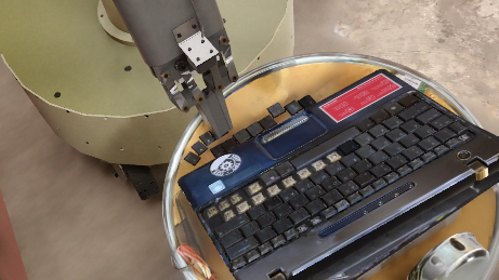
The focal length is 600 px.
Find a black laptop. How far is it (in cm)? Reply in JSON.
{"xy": [275, 226], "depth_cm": 57.3}
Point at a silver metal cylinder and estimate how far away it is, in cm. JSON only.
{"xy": [463, 252], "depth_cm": 53.7}
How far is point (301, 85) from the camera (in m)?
0.744
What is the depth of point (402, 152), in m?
0.586
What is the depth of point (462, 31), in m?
1.410
